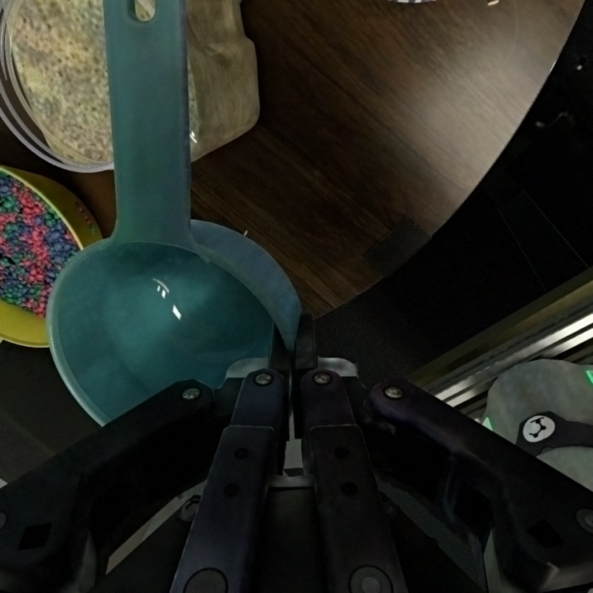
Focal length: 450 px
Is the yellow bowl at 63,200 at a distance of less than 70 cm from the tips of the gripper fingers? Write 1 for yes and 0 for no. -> 1
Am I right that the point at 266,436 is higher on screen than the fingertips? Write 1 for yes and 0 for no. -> 0
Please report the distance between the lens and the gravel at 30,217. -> 39.4 cm
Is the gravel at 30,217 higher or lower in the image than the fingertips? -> higher
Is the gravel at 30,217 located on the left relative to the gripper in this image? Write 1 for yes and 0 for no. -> 1
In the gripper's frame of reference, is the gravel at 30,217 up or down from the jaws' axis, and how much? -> 3.0 cm down
